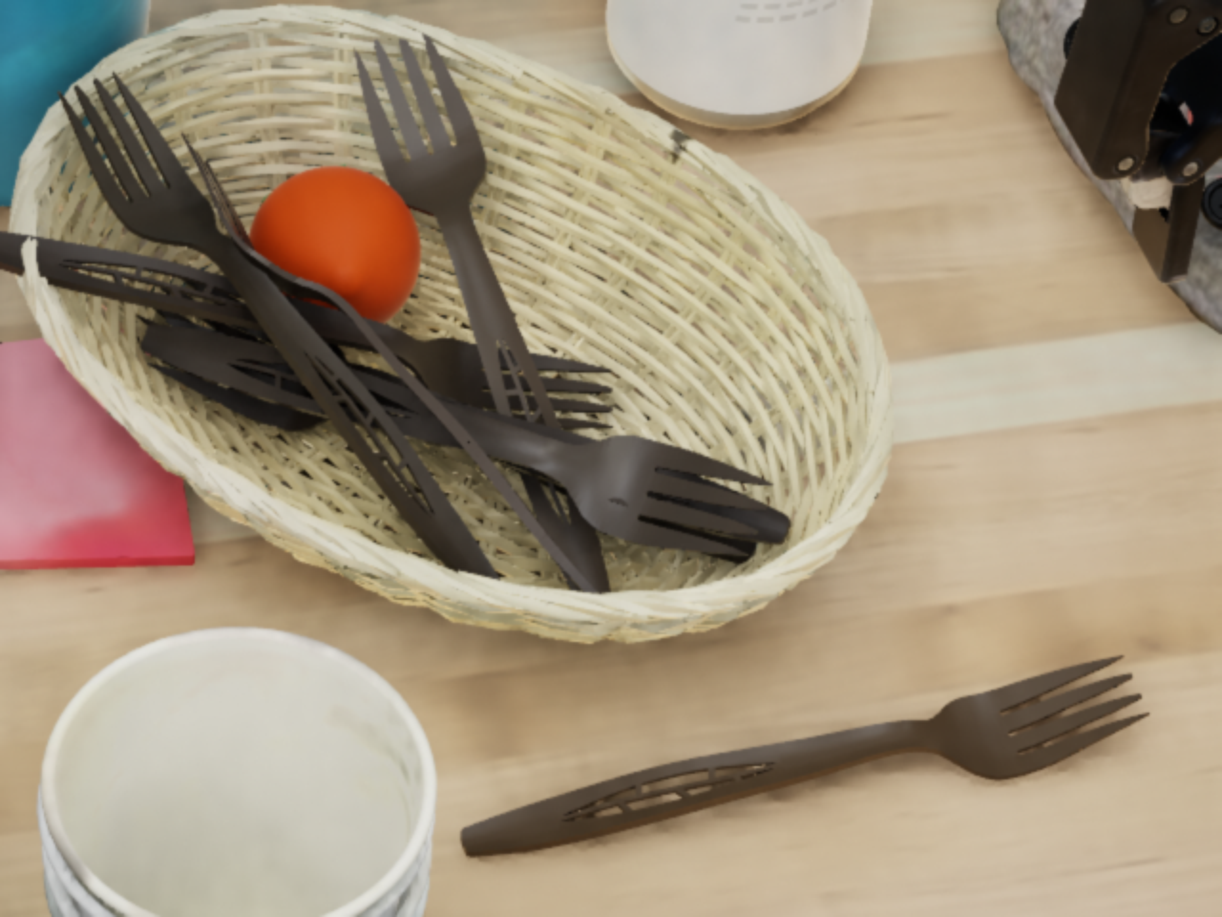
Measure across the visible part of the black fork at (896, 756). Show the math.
True size ~ 16.2 cm
Opposite edges: (487, 855), (1141, 698)
Size in the image = sqrt((1141 - 487)**2 + (855 - 698)**2) = 673 px
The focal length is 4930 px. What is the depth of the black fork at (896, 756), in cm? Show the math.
Depth = focal length * true size / size in the image = 4930 * 16.2 / 673 = 118.7 cm
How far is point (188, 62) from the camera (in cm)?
123.8
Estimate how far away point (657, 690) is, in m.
1.177
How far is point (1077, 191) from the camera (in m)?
1.296
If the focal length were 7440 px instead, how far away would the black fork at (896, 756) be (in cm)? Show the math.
Depth = focal length * true size / size in the image = 7440 * 16.2 / 673 = 179.1 cm
